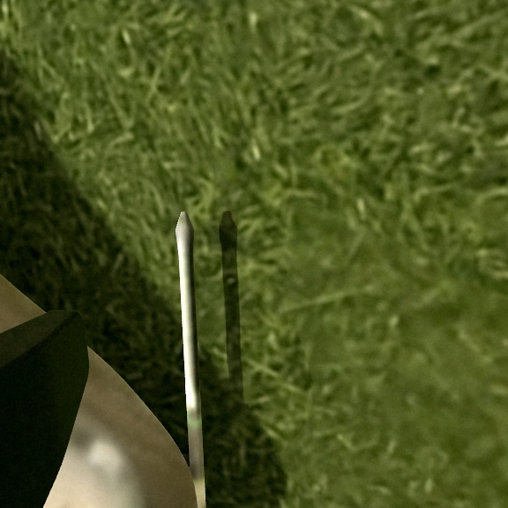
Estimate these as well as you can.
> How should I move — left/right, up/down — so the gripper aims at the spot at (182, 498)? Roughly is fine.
left by 0.05 metres and down by 0.08 metres
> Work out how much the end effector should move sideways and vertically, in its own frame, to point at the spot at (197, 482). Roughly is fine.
left by 0.04 metres and down by 0.08 metres
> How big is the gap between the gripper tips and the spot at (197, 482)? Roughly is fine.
0.12 metres
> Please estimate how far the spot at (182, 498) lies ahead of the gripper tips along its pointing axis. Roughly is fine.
0.06 metres
